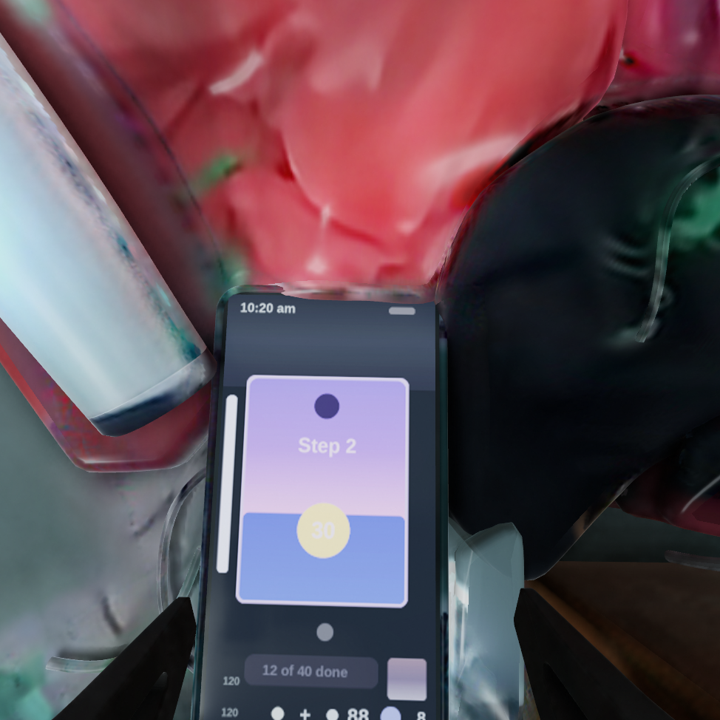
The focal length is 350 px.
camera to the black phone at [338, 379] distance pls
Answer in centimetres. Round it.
Roughly 12cm.

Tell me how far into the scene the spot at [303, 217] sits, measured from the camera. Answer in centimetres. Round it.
About 11cm from the camera.

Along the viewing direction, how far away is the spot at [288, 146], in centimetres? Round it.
About 12cm from the camera.

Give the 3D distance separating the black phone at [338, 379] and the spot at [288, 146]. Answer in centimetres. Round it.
roughly 8cm

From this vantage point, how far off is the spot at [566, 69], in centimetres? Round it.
About 9cm from the camera.

